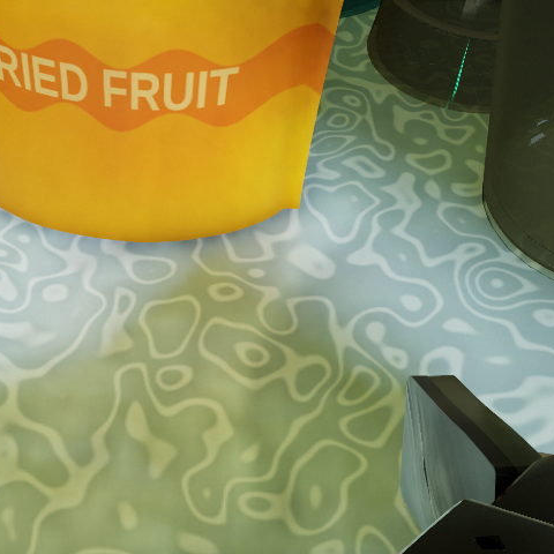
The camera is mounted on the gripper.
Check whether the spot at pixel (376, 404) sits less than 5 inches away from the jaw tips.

yes

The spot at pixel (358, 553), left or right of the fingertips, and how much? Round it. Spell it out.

right by two inches

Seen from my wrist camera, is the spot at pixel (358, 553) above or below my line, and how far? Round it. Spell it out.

down by two inches

